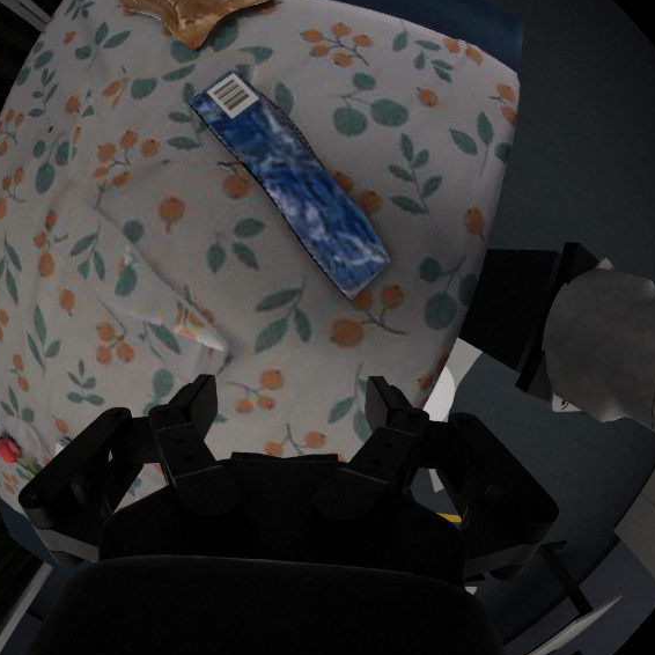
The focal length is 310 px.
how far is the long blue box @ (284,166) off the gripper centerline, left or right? Left: 0.3 inches.
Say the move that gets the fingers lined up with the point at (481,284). Right: 10.4 inches, up: 1.5 inches.
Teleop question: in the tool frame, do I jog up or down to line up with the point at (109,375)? Down.
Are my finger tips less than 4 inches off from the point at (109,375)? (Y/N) N.
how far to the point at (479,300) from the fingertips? 14.0 inches.
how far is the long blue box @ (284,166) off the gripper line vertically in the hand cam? Up: 5.4 inches.
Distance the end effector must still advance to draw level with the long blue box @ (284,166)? 3.9 inches.
